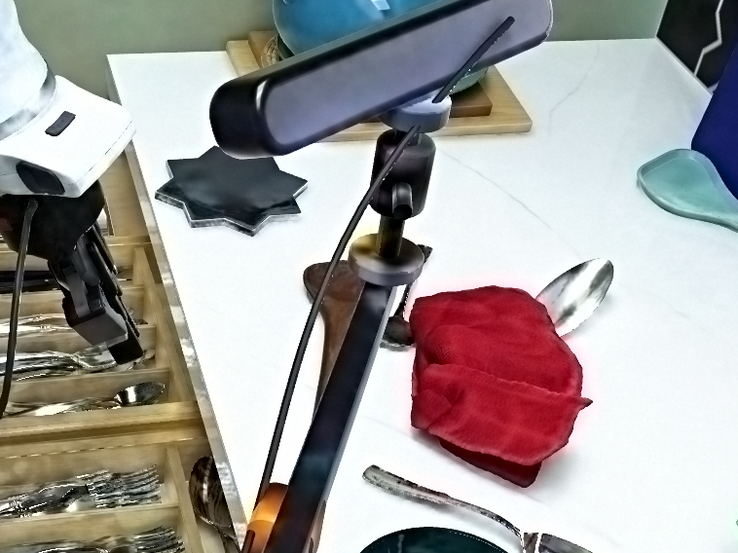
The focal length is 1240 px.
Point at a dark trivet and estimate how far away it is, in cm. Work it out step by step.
Location: (228, 201)
Edges: (169, 179), (298, 205)
Size in pixels = sqrt((298 - 169)^2 + (205 - 179)^2) = 132 px
Actual size ≈ 12.2 cm
Depth = focal length * actual size / size in pixels = 1240 * 12.2 / 132 = 114.6 cm
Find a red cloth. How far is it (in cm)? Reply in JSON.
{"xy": [512, 422], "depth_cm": 87.6}
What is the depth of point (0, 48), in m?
0.719
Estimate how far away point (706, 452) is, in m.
0.939
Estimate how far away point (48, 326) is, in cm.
125.6
